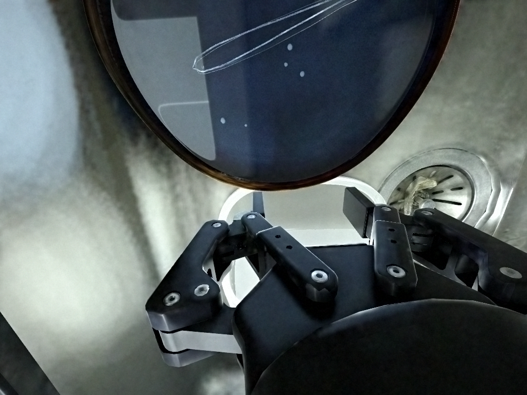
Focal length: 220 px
Operator: Is pixel (x=203, y=380) located on the left relative to the gripper in this image? (Y/N)
Robot: Y.
Operator: does the gripper need to shift left to line up with pixel (x=523, y=11)
(Y/N)
Robot: N.
Operator: Is the tool tip left of pixel (x=509, y=157)? (Y/N)
Robot: Y.
Operator: Which vertical way does the arm shift, in its camera's picture, to aim straight at pixel (x=509, y=157)?
Robot: Up.
Operator: What is the projected distance from the fingertips to pixel (x=203, y=380) along the approach direction?
Robot: Approximately 1.9 cm.
Operator: Measure how far pixel (x=203, y=380) sits above or below the gripper's centerline in the wrist view.
Robot: Down 27.0 cm.
